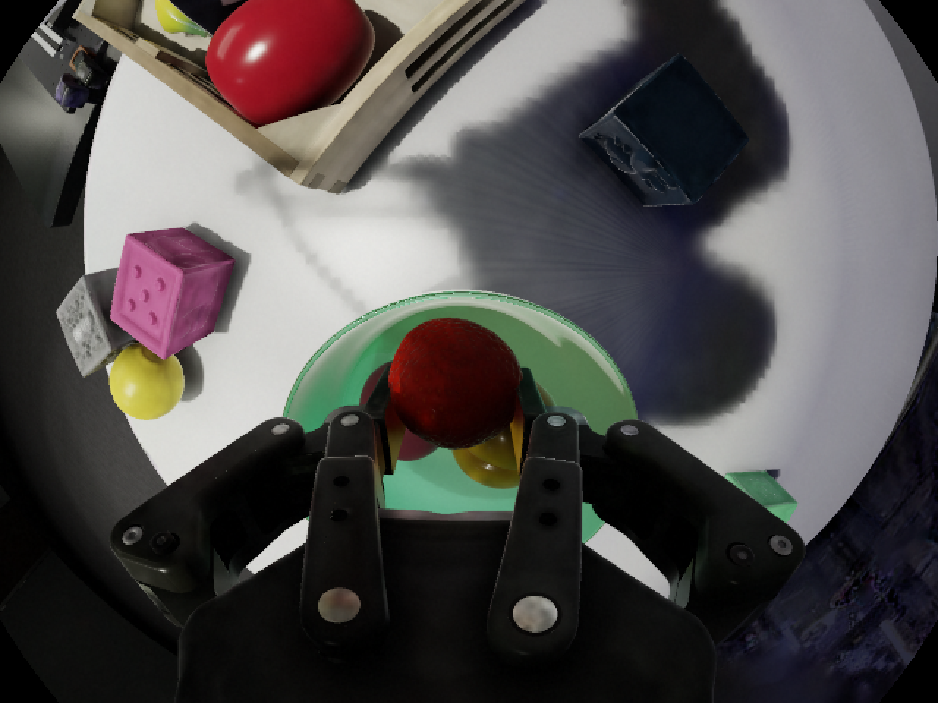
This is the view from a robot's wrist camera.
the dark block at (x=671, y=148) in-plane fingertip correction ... 93mm right, 102mm up
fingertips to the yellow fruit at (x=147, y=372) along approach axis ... 30mm
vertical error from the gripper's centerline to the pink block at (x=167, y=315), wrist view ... 28mm up
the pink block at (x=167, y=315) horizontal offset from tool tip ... 156mm left
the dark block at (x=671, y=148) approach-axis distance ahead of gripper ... 26mm
